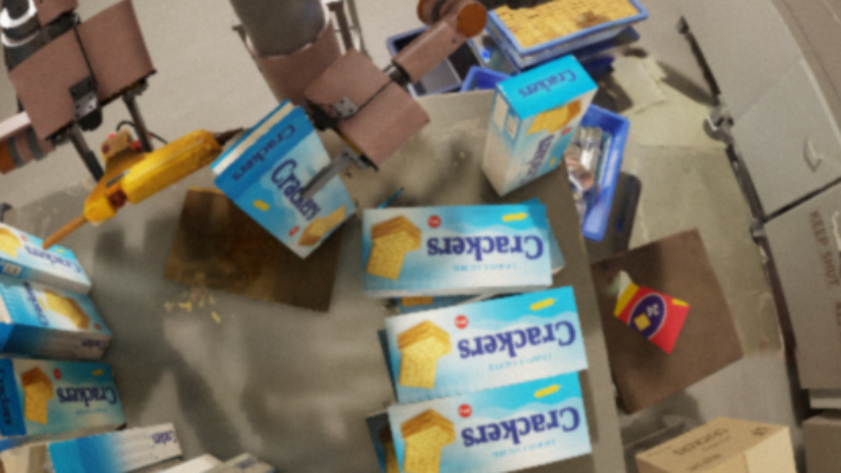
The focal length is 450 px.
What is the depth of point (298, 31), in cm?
68.5
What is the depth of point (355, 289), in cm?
68.0
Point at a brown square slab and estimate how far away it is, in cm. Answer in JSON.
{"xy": [695, 353], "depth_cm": 92.8}
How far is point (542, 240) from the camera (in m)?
0.597
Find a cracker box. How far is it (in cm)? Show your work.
Location: (436, 358)
Endpoints: (392, 361), (579, 328)
Size in the image = √((579 - 392)² + (361 - 328)²) = 190 px
Actual size ≈ 24.4 cm
Depth = focal length × actual size / size in the image = 450 × 24.4 / 190 = 57.8 cm
